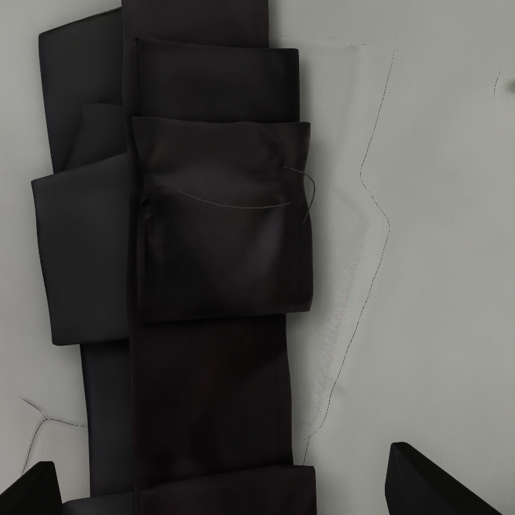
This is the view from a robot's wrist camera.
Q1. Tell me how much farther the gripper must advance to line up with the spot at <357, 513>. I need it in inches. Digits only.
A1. 1.1

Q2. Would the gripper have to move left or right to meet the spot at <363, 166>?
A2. right

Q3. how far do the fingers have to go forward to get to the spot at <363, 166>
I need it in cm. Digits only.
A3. 6.4

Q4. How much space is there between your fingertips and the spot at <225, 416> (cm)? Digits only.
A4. 3.5

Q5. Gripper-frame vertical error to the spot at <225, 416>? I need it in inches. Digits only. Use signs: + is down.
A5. 0.5

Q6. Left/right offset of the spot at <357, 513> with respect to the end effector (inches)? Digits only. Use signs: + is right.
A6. 1.5

